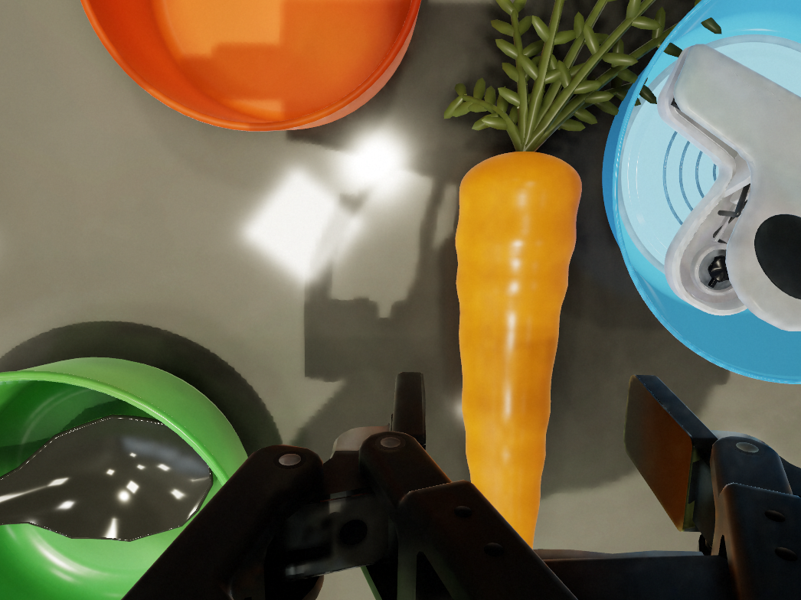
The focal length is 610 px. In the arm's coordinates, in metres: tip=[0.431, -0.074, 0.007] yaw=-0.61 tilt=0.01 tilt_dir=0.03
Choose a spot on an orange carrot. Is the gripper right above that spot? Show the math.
Orange carrot: at (512, 207)
Where the gripper would land: (516, 391)
Gap right in the image: about -0.004 m
Gap up in the image: about 0.052 m
Image right, in the arm's axes = (cos(yaw), sin(yaw)) = (cos(-0.61), sin(-0.61)) = (0.820, -0.573)
Image up, in the arm's axes = (-sin(yaw), cos(yaw)) = (0.573, 0.820)
Move = gap right * image right + gap up * image up = -0.004 * (0.820, -0.573) + 0.052 * (0.573, 0.820) = (0.027, 0.045) m
New position = tip + move = (0.431, -0.074) + (0.027, 0.045) = (0.458, -0.029) m
Distance to move = sqrt(0.027^2 + 0.045^2) = 0.052 m
Lined up (within 0.02 m)? 0.052 >= 0.02, so no
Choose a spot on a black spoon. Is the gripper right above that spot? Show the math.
Black spoon: at (87, 494)
Where the gripper would land: (516, 391)
Gap right in the image: about -0.138 m
Gap up in the image: about -0.052 m
Image right, in the arm's axes = (cos(yaw), sin(yaw)) = (cos(-0.61), sin(-0.61)) = (0.820, -0.573)
Image up, in the arm's axes = (-sin(yaw), cos(yaw)) = (0.573, 0.820)
Move = gap right * image right + gap up * image up = -0.138 * (0.820, -0.573) + (-0.052) * (0.573, 0.820) = (-0.143, 0.036) m
New position = tip + move = (0.431, -0.074) + (-0.143, 0.036) = (0.288, -0.038) m
Distance to move = sqrt((-0.143)^2 + 0.036^2) = 0.147 m
Lined up (within 0.02 m)? 0.147 >= 0.02, so no
